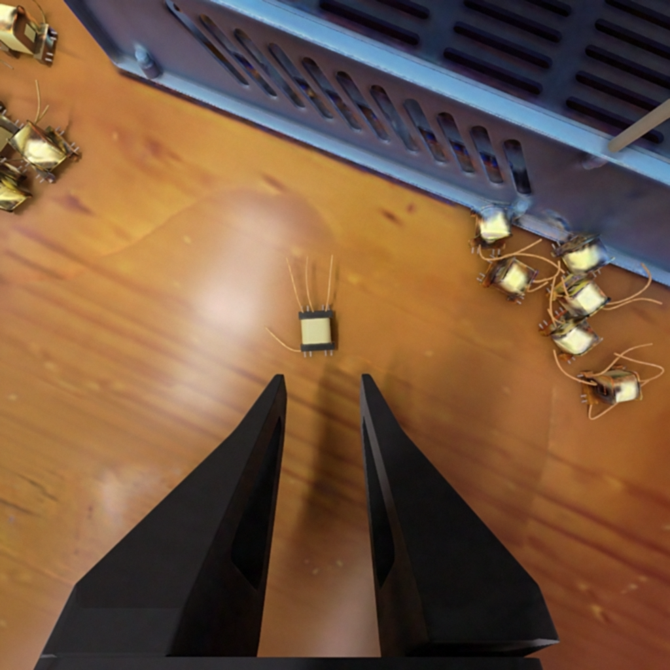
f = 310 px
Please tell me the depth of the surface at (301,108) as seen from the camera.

142 millimetres

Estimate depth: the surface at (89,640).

43 millimetres

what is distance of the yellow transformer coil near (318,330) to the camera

146 millimetres

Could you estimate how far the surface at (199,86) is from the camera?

153 millimetres

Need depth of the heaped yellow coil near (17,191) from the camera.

148 millimetres

